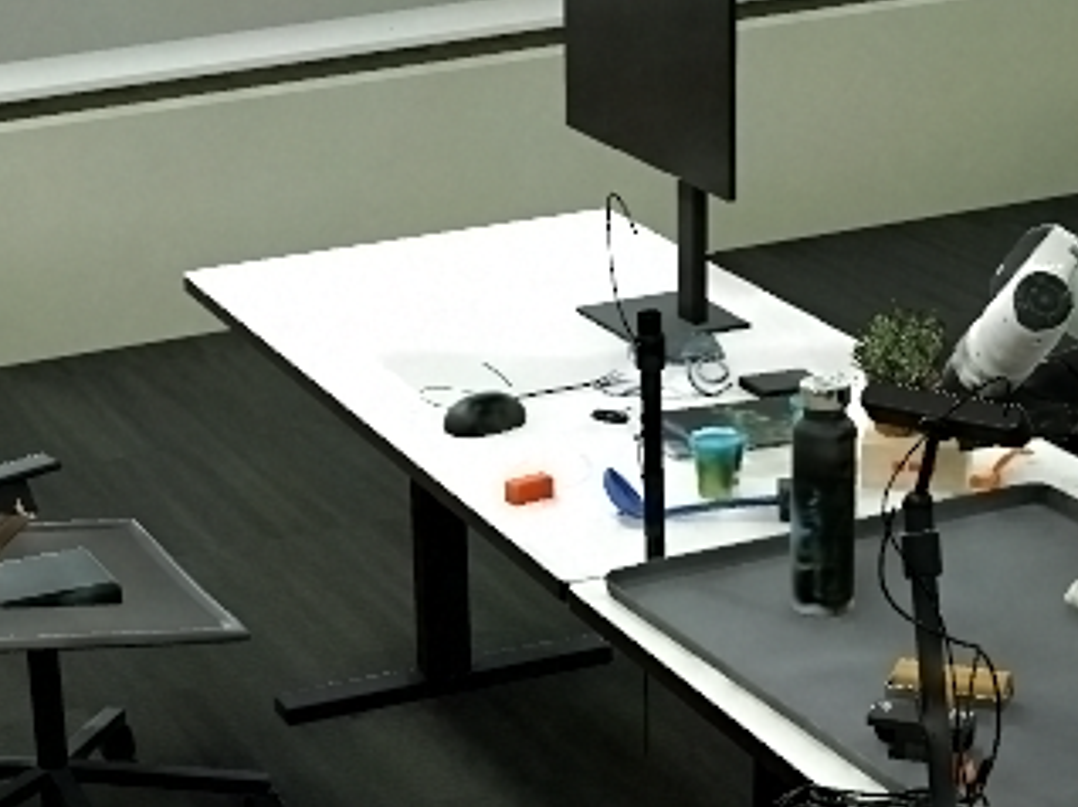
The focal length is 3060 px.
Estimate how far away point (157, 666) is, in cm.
541.6
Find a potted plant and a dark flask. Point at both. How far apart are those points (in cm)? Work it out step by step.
Potted plant: at (889, 357), depth ≈ 383.2 cm
Dark flask: at (815, 578), depth ≈ 345.2 cm
Offset across the image ≈ 33.6 cm
Depth offset = 383.2 − 345.2 = 38.0 cm
Straight-line distance = √(offset across the image² + depth offset²) = √(33.6² + 38.0²) = 50.7 cm
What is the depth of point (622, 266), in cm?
486.4
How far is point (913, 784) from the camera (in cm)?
306.5
